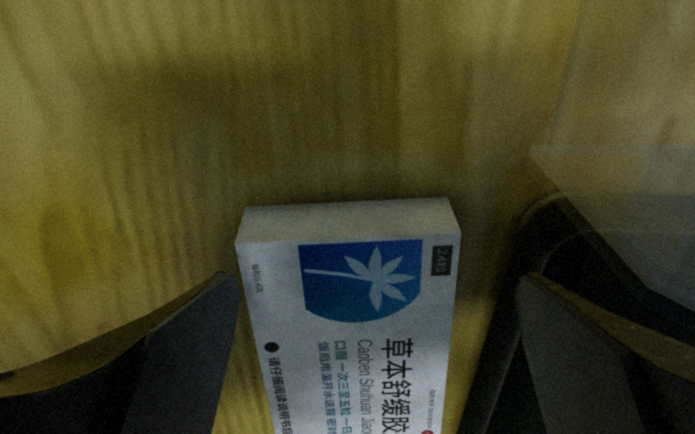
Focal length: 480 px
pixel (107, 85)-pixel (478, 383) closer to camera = pixel (107, 85)
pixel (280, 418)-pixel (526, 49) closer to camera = pixel (526, 49)
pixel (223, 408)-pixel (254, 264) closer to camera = pixel (254, 264)
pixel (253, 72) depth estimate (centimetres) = 15.1
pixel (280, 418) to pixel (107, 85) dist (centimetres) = 14.8
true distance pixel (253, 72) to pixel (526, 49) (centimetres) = 8.4
